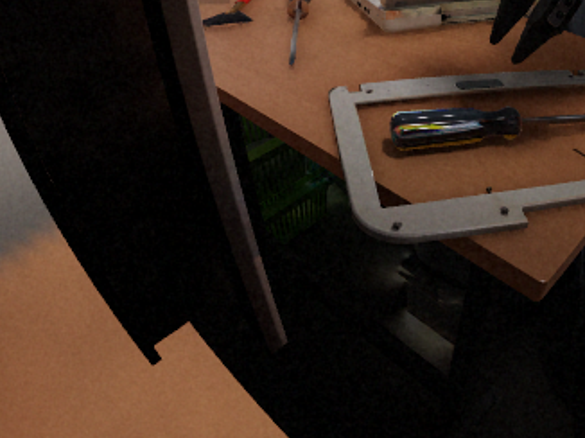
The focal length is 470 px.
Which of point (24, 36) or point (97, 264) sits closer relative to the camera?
point (24, 36)

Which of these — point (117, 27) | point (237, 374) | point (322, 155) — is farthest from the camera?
point (237, 374)

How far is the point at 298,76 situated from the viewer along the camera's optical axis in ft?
1.431

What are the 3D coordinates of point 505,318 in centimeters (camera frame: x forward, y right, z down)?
(108.5, 53.0, 25.9)

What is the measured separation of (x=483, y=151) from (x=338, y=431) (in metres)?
0.826

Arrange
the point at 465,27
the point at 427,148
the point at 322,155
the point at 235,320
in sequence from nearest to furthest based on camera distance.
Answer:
the point at 427,148
the point at 322,155
the point at 465,27
the point at 235,320

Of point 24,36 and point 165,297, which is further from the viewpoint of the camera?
point 165,297

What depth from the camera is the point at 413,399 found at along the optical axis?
38.63 inches

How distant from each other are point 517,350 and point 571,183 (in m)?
0.895

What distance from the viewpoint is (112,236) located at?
317 millimetres

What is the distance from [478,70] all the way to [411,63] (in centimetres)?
6.5

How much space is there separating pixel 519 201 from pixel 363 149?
11.4 centimetres

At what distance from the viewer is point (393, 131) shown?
0.312 metres

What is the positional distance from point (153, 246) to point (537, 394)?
0.950 m

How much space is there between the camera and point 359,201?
0.932ft

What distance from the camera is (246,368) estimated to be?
3.649 feet

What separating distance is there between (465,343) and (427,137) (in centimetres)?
32.2

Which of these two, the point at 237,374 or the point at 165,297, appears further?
the point at 237,374

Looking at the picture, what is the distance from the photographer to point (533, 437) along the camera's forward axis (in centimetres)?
84.9

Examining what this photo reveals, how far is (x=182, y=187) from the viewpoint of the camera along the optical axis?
0.336 metres

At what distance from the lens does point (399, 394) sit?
0.998 meters

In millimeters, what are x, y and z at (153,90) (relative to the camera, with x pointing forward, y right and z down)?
(284, -90, -80)

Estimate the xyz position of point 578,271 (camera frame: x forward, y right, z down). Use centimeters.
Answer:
(99.0, 69.1, 13.7)
